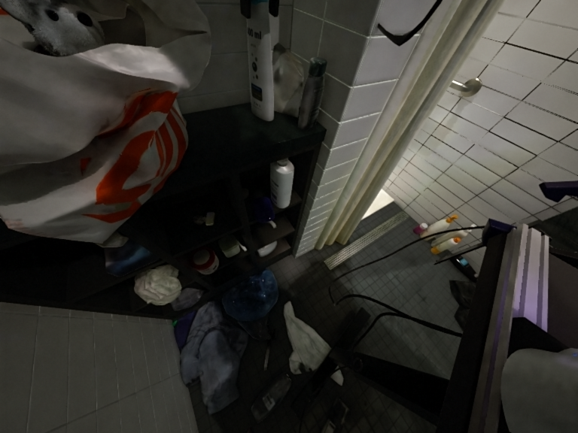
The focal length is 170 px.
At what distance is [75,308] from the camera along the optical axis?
48.3 centimetres

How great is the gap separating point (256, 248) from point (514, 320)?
0.76 m

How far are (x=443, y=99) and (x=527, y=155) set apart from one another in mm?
504

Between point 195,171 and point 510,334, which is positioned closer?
point 510,334

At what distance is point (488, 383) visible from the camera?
0.659 feet

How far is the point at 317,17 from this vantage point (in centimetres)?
36.1

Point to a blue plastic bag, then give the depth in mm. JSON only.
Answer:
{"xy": [263, 292], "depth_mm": 977}

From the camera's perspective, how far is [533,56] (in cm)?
74.2

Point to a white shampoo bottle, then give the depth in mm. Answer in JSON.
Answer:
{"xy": [261, 101], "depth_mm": 423}

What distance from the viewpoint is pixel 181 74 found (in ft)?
0.66

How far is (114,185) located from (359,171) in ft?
2.11

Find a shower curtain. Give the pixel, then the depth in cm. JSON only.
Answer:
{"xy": [428, 80], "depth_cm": 43.5}

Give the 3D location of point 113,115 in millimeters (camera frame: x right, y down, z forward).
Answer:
(-190, -110, 187)

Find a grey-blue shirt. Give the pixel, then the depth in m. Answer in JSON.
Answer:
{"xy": [205, 352], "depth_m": 0.837}

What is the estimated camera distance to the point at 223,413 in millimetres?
782

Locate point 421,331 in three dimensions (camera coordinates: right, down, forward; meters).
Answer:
(0.785, 0.687, 1.028)

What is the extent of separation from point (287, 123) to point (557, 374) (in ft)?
1.83

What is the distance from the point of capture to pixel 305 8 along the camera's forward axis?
37.4 cm

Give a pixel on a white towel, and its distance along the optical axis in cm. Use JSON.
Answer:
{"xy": [315, 349], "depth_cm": 93.1}

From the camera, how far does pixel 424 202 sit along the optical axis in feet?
4.47

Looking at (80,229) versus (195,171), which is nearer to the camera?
(80,229)

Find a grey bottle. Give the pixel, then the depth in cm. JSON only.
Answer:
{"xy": [312, 90], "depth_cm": 37.6}

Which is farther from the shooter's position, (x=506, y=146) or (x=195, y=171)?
(x=506, y=146)
